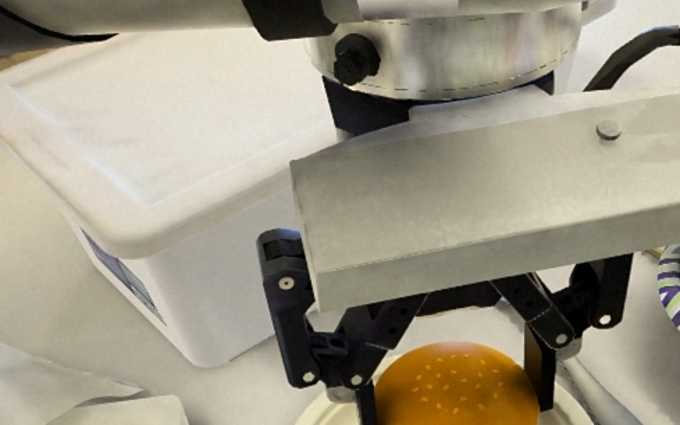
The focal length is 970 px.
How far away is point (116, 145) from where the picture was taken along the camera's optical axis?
49.4 cm

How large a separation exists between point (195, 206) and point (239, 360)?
0.403 ft

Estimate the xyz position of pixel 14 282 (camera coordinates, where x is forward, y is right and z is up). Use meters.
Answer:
(0.611, -0.202, -0.044)

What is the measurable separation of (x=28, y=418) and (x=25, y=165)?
0.413 ft

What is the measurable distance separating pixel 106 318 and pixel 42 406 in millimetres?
112

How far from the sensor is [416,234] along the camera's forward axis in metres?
0.24

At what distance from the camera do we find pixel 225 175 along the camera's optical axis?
45.9 centimetres

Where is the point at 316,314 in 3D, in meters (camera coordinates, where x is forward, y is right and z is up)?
(0.554, -0.013, -0.059)

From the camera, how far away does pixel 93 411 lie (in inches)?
18.80

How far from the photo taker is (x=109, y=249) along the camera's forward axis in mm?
435

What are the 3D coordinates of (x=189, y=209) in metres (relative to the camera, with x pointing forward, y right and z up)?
(0.441, -0.067, 0.001)

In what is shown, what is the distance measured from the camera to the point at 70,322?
574 millimetres

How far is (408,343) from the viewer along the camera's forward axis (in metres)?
0.53

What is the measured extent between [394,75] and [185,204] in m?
0.19

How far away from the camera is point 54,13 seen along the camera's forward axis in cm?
18.8

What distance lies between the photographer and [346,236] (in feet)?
0.78
